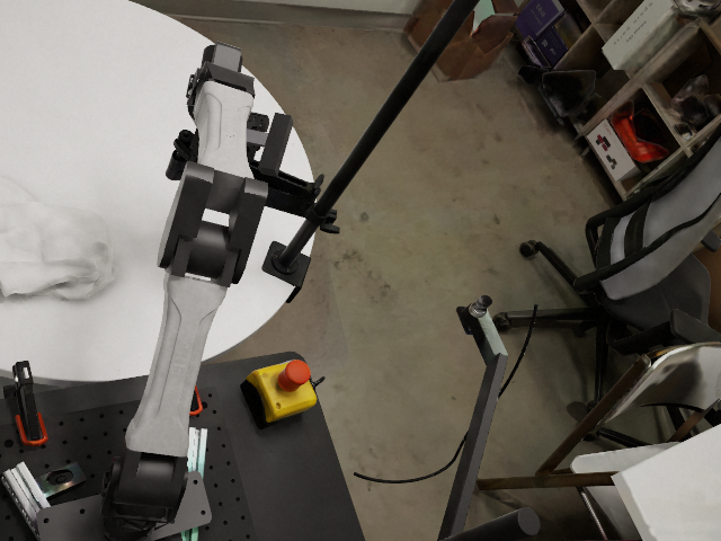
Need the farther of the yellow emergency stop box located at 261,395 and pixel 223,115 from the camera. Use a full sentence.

Of the yellow emergency stop box located at 261,395 and pixel 223,115, the camera is farther from the yellow emergency stop box located at 261,395.

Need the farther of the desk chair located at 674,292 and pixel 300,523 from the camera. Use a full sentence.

Of the desk chair located at 674,292 and pixel 300,523, the camera is farther from the desk chair located at 674,292.

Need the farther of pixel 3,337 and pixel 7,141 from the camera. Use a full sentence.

Of pixel 3,337 and pixel 7,141, the camera is farther from pixel 7,141.

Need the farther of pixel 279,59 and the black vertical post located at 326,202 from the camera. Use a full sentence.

Of pixel 279,59 and the black vertical post located at 326,202, the camera is farther from pixel 279,59.

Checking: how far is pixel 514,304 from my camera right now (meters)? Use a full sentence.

The depth of pixel 514,304 is 2.64 metres.

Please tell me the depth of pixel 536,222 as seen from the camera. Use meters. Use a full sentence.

Looking through the camera, pixel 536,222 is about 2.93 metres away.

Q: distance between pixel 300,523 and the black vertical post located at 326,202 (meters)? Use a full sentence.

The actual distance between pixel 300,523 and the black vertical post located at 326,202 is close to 0.52 metres.

